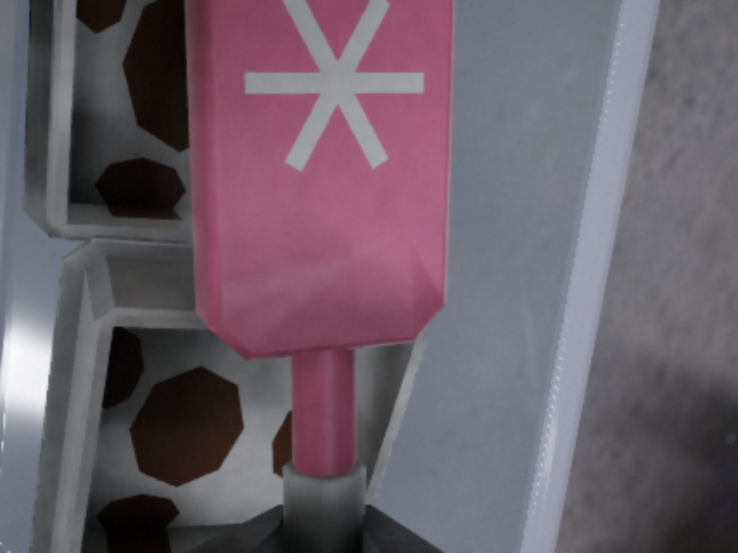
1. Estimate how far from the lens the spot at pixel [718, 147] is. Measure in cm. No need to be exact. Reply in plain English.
Somewhere near 25 centimetres.
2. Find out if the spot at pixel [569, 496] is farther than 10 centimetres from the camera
yes
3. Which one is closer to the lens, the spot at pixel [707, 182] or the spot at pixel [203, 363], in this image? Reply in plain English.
The spot at pixel [203, 363] is closest.
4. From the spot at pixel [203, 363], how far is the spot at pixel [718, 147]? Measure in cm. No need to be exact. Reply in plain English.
My estimate is 15 centimetres.
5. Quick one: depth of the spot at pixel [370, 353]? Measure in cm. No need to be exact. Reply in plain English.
About 19 centimetres.
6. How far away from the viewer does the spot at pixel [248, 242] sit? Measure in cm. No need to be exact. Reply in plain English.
Its depth is about 14 centimetres.
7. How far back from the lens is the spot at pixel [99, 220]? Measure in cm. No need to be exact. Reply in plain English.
Maybe 17 centimetres.
